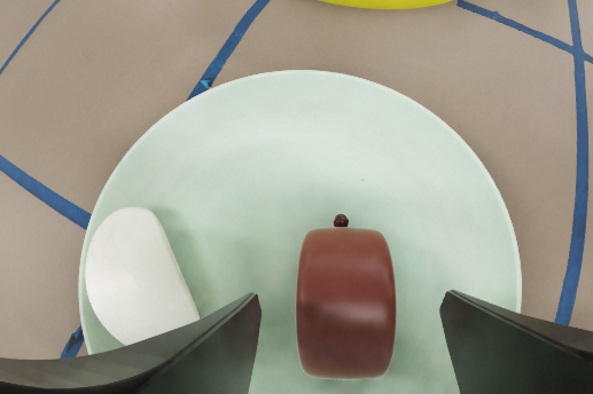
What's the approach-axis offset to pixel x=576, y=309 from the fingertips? 1.6 cm
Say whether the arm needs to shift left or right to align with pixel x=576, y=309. right
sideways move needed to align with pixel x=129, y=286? left: 8.4 cm
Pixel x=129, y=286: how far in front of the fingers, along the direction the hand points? 0.6 cm
